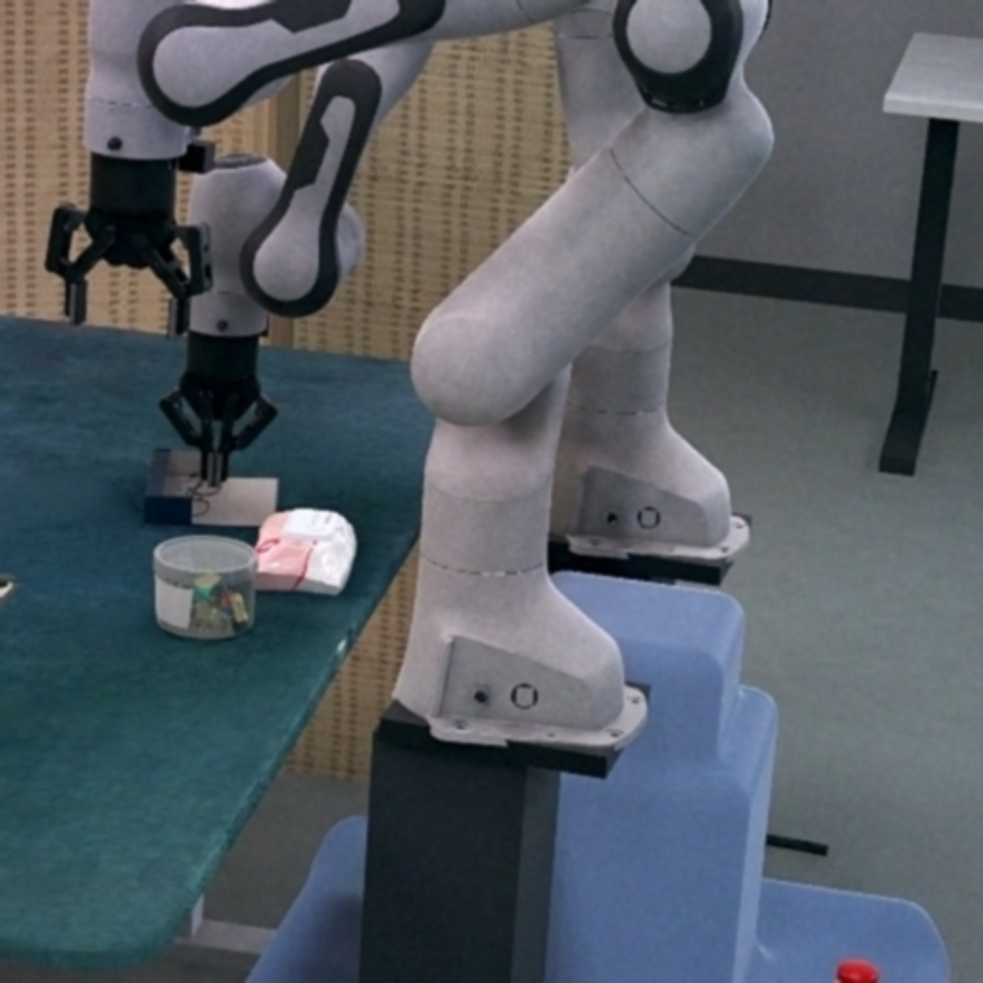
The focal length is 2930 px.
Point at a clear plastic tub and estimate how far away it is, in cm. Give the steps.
Pixel: (208, 621)
Endpoints: (155, 604), (253, 608)
Size in pixels = sqrt((253 - 155)^2 + (608 - 604)^2) = 98 px
Physical size ≈ 9.1 cm
Distance from the camera = focal length * physical size / size in pixels = 2930 * 9.1 / 98 = 272.1 cm
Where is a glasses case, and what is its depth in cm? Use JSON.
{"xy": [225, 509], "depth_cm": 306.1}
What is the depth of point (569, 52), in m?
2.858
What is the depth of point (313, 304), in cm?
287.9
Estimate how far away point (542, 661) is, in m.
2.510
